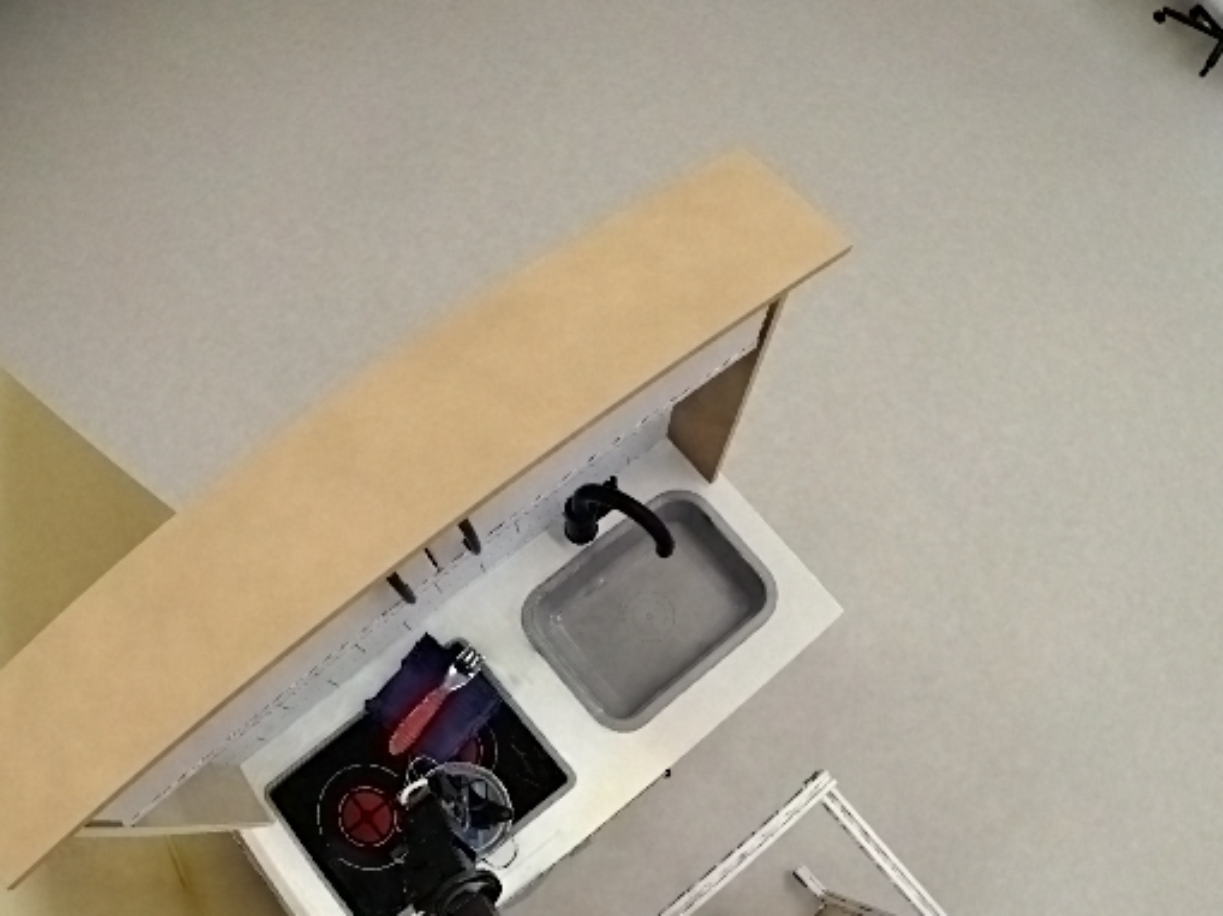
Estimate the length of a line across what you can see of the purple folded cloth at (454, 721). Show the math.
Physical span ≈ 10.1 cm
Endpoints: (419, 757), (490, 686)
Apparent span = sqrt((490 - 419)^2 + (757 - 686)^2) = 100 px
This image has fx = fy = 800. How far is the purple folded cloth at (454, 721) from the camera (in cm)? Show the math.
Depth = focal length * physical span / apparent span = 800 * 10.1 / 100 = 80.8 cm
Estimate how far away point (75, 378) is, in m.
1.567
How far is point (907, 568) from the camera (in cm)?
160.6
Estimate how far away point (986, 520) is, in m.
1.658
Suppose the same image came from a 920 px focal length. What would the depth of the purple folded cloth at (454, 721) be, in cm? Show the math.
Depth = focal length * physical span / apparent span = 920 * 10.1 / 100 = 92.9 cm
